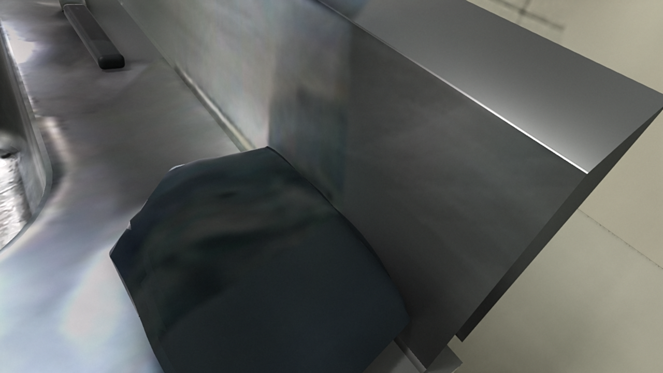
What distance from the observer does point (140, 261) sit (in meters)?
0.16

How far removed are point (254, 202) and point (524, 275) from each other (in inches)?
20.54

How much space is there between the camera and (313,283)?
16.8cm

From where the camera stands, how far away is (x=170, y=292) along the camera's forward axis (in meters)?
0.15

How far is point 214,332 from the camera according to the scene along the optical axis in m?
0.14

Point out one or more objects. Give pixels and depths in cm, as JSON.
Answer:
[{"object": "dark cloth", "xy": [205, 266], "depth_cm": 15.9}, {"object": "black handled knife", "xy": [97, 44], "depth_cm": 32.5}]

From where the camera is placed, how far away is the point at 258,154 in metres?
0.24

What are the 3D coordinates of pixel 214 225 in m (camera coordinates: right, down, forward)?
(-0.052, 0.018, 0.175)

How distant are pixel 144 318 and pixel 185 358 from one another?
26mm

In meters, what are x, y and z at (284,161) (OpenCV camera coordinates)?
(-0.028, -0.015, 0.232)

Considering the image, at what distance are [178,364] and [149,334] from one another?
1.9cm

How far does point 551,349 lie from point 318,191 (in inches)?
21.72

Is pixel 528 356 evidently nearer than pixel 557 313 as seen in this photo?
No

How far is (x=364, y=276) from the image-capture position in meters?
0.18

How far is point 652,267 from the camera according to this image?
0.45 m

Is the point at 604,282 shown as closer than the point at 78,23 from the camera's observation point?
No

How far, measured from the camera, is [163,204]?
0.19m
